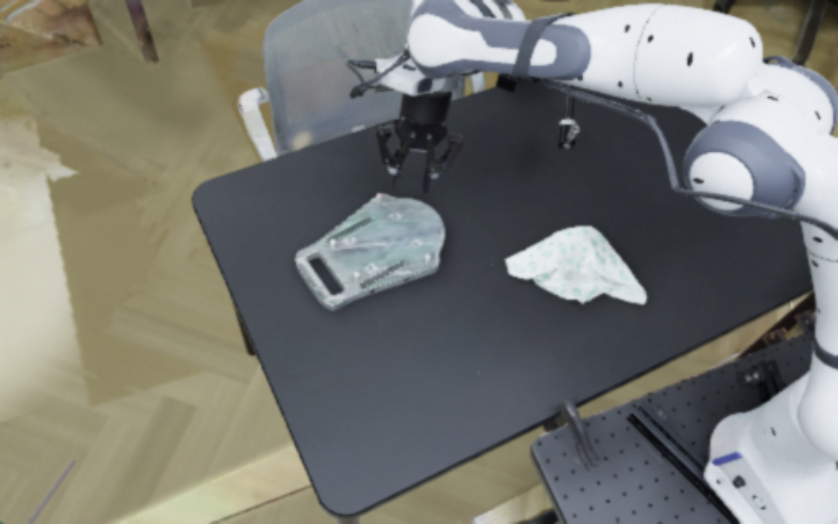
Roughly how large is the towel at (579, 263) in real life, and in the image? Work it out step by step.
Real size ≈ 22.3 cm
Edge pixels: (506, 262), (626, 265)
Apparent size = √((626 - 506)² + (265 - 262)²) = 120 px
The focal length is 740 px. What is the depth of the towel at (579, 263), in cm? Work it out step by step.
Distance = focal length × real size / apparent size = 740 × 22.3 / 120 = 137.5 cm
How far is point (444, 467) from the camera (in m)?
1.17
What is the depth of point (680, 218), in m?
1.47
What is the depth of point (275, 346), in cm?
125.6
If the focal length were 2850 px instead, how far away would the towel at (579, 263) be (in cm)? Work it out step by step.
Distance = focal length × real size / apparent size = 2850 × 22.3 / 120 = 529.6 cm
